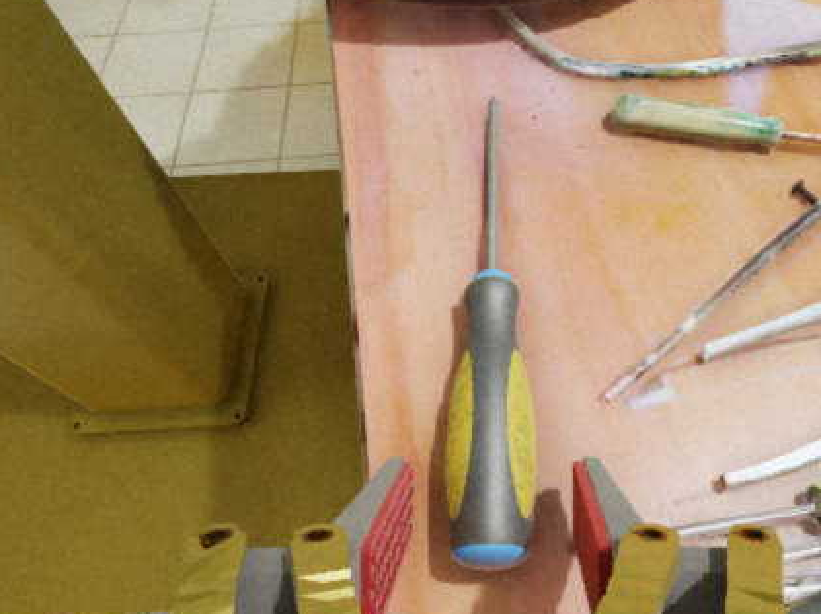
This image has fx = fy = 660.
1. Work out how far the gripper fingertips are from the green screwdriver near 753,127.
About 18.8 centimetres straight-line.
2. What lateral and vertical jog brings the TCP onto the line toward pixel 683,104?
You'd go 8.1 centimetres right and 13.6 centimetres up.
3. How big is the gap between the gripper tips and pixel 818,476?
10.7 centimetres away.
4. Tell me the along-axis distance from the gripper's tips to pixel 683,104.
About 9.1 centimetres.
